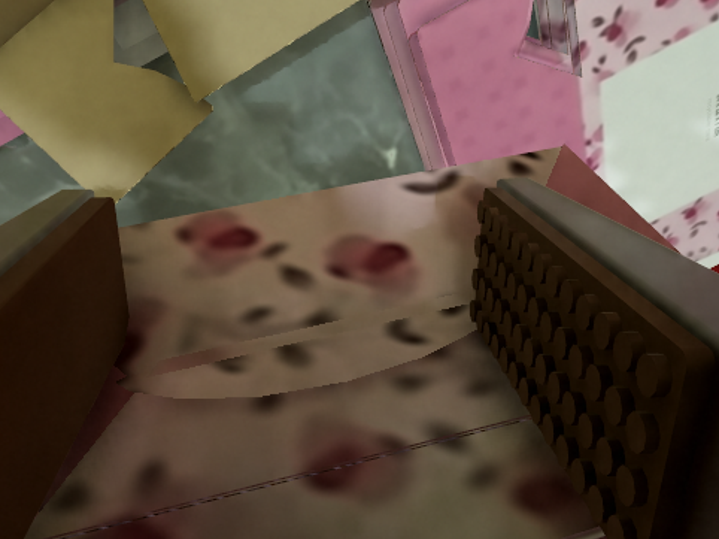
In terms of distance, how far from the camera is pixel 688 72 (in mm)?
374

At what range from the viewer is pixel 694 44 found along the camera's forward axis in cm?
36.3

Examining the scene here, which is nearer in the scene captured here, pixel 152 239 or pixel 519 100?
pixel 152 239

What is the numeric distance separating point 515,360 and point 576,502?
0.017m

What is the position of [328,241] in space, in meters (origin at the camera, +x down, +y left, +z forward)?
(-0.004, 0.005, 0.114)

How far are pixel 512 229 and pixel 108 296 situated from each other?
0.051m

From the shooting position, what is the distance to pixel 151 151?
24.0 cm

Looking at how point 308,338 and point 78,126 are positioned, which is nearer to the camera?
point 308,338

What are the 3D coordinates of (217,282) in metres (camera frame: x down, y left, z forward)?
(0.002, 0.022, 0.105)

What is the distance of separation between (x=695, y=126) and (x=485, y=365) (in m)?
0.358

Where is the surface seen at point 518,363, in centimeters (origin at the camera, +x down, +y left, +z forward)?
(1.1, -1.8, 8.2)

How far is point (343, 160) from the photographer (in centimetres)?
35.3

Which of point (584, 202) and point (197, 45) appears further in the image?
point (197, 45)

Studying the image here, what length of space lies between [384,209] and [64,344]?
0.063m

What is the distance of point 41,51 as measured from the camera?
9.41 inches

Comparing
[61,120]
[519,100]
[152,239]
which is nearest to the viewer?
[152,239]

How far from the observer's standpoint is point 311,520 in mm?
76

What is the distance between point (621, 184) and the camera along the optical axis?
1.356 ft

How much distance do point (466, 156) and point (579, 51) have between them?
68mm

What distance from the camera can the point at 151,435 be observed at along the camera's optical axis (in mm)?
84

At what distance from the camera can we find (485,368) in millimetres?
95

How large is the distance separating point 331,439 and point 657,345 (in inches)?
1.71

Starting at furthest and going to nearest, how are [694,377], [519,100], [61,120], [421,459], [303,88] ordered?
[519,100] > [303,88] > [61,120] > [421,459] > [694,377]
